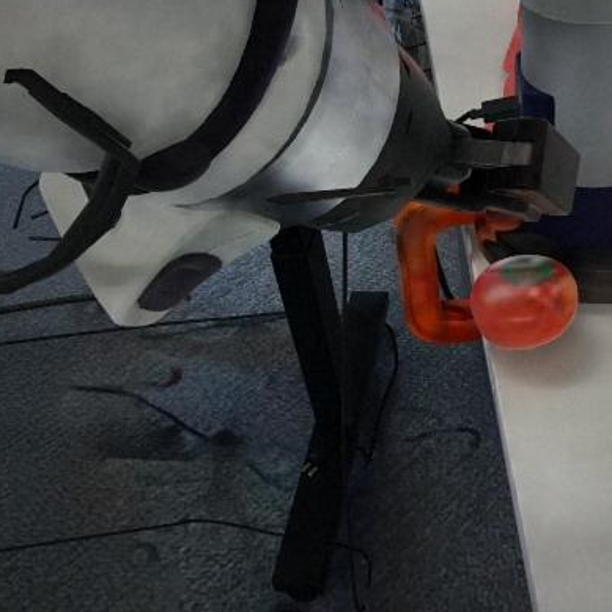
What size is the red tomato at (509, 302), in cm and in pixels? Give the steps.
Actual size ≈ 5.9 cm
Edges: (470, 302), (576, 302)
Size in the image = 576 - 470 = 106 px
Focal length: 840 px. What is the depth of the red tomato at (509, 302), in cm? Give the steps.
Distance from the camera = focal length · actual size / size in the image = 840 · 5.9 / 106 = 46.8 cm
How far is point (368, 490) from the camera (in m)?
1.33
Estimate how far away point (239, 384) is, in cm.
153.4
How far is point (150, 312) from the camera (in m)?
0.28
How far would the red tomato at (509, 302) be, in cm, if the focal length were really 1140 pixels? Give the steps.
Distance from the camera = focal length · actual size / size in the image = 1140 · 5.9 / 106 = 63.5 cm
